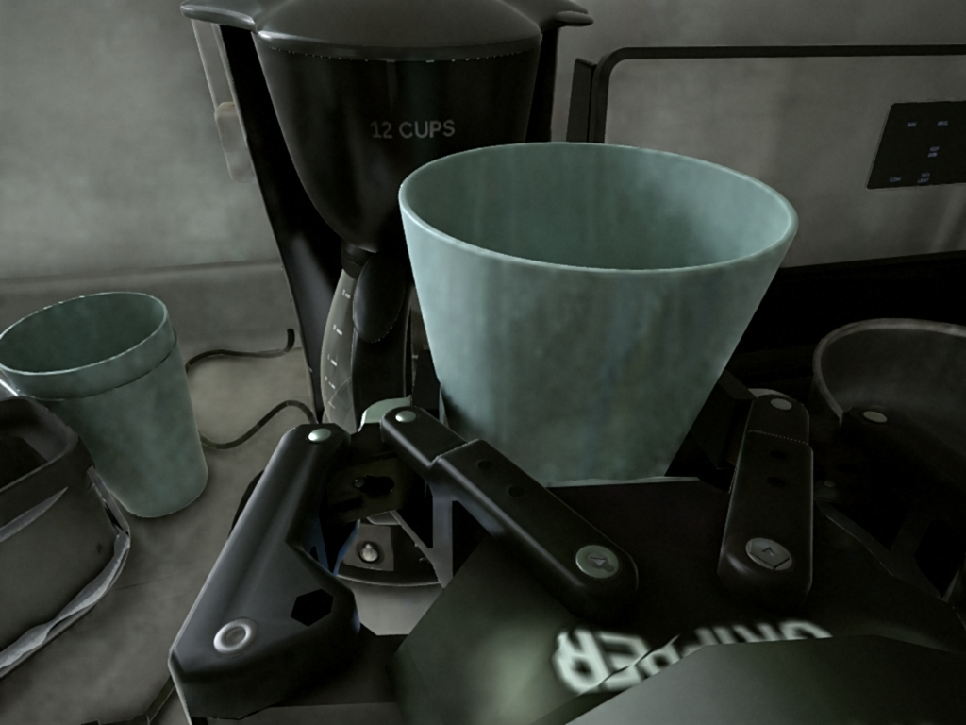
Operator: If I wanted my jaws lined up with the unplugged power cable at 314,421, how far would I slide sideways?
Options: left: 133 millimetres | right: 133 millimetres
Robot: left: 133 millimetres
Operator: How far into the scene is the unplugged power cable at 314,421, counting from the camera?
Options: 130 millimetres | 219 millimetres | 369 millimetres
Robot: 369 millimetres
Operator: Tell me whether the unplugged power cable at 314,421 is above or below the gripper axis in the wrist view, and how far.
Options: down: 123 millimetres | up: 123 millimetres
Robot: down: 123 millimetres
